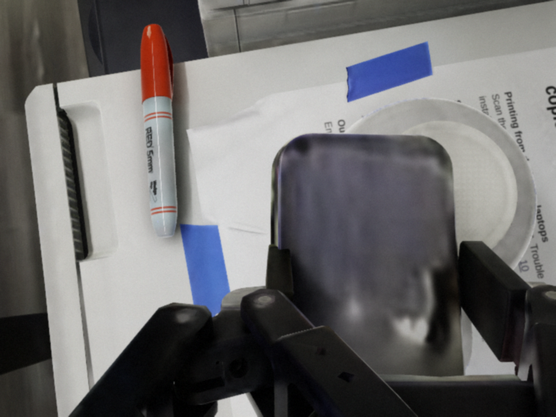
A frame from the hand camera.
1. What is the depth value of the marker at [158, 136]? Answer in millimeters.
around 312 millimeters
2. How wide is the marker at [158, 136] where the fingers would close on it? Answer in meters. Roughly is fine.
around 0.02 meters
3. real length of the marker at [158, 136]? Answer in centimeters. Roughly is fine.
around 9 centimeters
